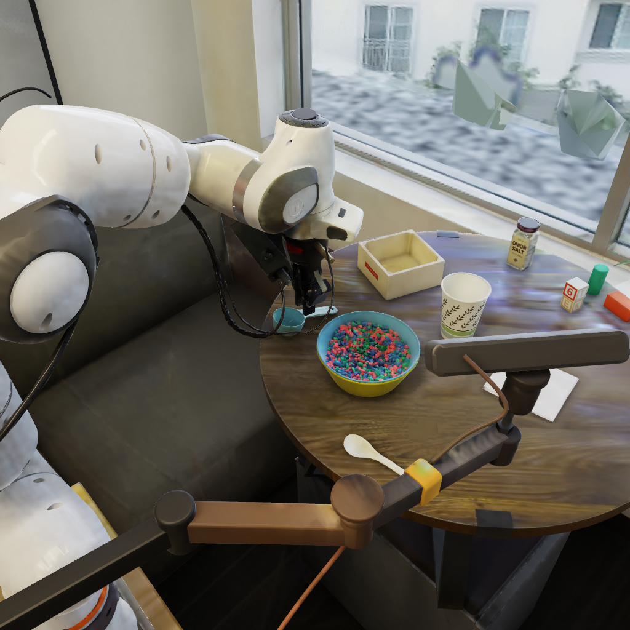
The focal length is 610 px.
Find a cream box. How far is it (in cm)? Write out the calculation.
Position in the image: (404, 273)
Opposite edges: (363, 273), (439, 254)
Size in the image = √((439 - 363)² + (273 - 254)²) = 78 px
Real size ≈ 16.1 cm
Distance from the camera = focal length · real size / size in the image = 610 · 16.1 / 78 = 125.9 cm
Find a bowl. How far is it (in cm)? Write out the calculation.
Position in the image: (329, 330)
Opposite edges: (316, 347), (420, 347)
Size in the image = 420 - 316 = 104 px
Real size ≈ 17.5 cm
Distance from the camera = focal length · real size / size in the image = 610 · 17.5 / 104 = 102.6 cm
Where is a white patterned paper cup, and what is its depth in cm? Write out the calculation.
Position in the image: (462, 309)
Opposite edges: (441, 305), (484, 305)
Size in the image = 484 - 441 = 43 px
Real size ≈ 7.5 cm
Distance from the camera = focal length · real size / size in the image = 610 · 7.5 / 43 = 106.4 cm
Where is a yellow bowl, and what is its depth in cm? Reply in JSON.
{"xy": [365, 389], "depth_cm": 99.8}
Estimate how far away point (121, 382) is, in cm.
191.7
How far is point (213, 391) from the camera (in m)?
1.885
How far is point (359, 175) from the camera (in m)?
2.101
